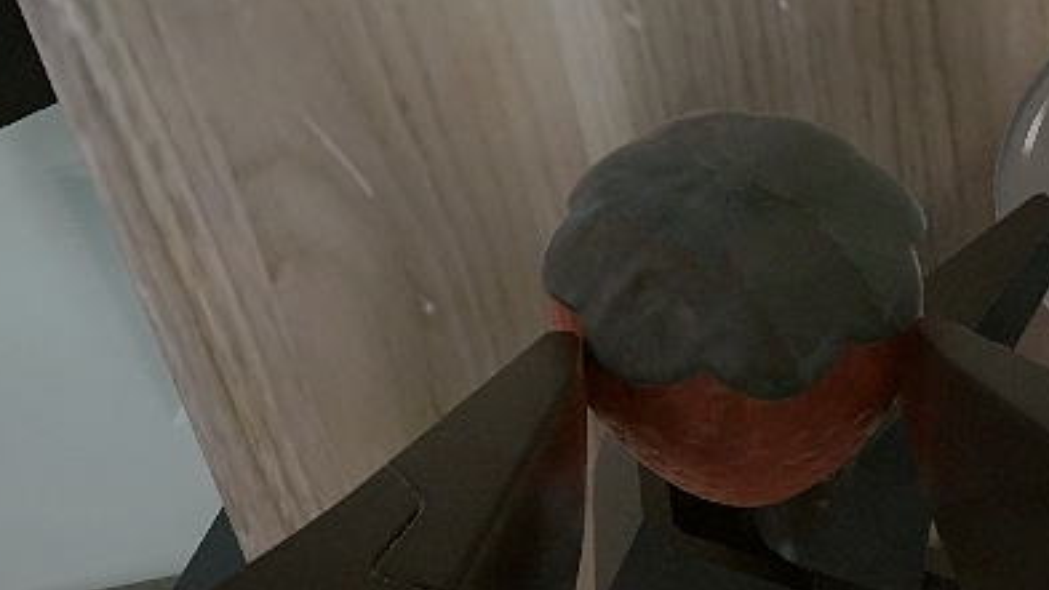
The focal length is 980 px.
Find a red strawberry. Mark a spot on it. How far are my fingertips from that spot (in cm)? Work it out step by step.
Where the fingertips would meet: pixel (735, 370), depth: about 10.9 cm
Red strawberry: pixel (775, 367), depth: about 9.4 cm
Ahead = object depth - fingertip depth = 9.4 - 10.9 = -1.5 cm
Right of the fingertips: about 0.2 cm
Down from the fingertips: about -0.4 cm
Straight-line distance = sqrt(ahead^2 + right^2 + down^2) = sqrt((-1.5)^2 + 0.2^2 + (-0.4)^2) = 1.6 cm
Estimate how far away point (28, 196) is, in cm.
74.5
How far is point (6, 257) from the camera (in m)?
0.760
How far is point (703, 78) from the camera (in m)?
0.213
